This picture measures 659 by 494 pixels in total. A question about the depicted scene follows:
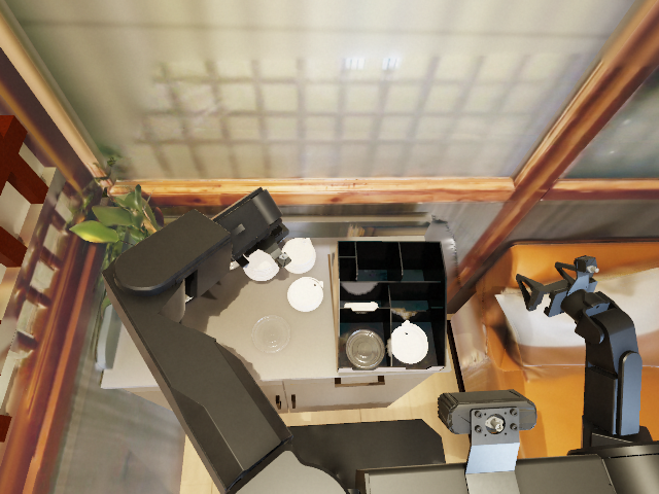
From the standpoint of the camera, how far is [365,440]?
1382 millimetres

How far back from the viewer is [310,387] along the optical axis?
1.12 m

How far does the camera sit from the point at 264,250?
2.777ft

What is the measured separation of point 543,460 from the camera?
42.4 centimetres

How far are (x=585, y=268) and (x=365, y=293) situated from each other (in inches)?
18.35

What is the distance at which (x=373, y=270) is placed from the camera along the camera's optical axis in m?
1.07

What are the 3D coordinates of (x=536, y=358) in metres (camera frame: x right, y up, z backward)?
(0.678, -0.365, -1.294)

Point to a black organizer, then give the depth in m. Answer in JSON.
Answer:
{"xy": [422, 279], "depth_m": 1.065}

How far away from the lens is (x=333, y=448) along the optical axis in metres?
1.36

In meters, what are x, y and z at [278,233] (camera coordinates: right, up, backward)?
(-0.113, 0.031, -0.875)

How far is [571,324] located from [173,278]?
45.03 inches

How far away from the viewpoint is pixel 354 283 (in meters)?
0.93

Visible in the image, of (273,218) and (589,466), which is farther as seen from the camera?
(273,218)

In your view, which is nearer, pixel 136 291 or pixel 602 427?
pixel 136 291

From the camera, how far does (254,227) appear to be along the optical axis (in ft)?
2.28

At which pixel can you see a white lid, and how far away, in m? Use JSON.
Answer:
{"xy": [303, 296], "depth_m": 1.005}

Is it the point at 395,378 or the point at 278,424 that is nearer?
the point at 278,424

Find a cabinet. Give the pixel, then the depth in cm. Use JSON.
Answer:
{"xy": [342, 399], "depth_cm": 136.7}

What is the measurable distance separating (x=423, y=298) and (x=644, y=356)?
802 millimetres

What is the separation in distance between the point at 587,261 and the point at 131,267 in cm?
75.9
